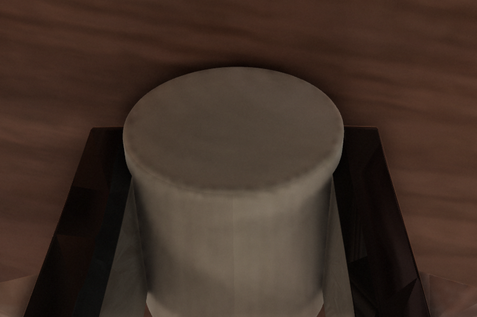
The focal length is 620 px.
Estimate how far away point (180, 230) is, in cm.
7.3
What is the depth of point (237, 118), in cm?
8.1
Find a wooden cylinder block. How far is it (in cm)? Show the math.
Pixel: (231, 134)
Edges: (134, 191), (330, 191)
Apparent size = 330 - 134 = 196 px
Real size ≈ 2.4 cm
Depth = focal length × real size / apparent size = 620 × 2.4 / 196 = 7.6 cm
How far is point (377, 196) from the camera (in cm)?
7.3
